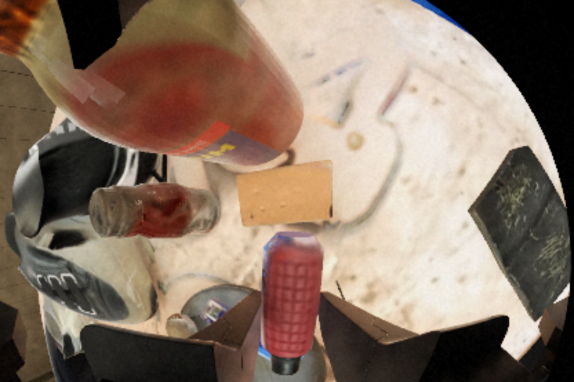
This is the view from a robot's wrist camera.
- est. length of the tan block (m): 0.059
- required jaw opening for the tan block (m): 0.034
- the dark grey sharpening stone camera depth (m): 0.088
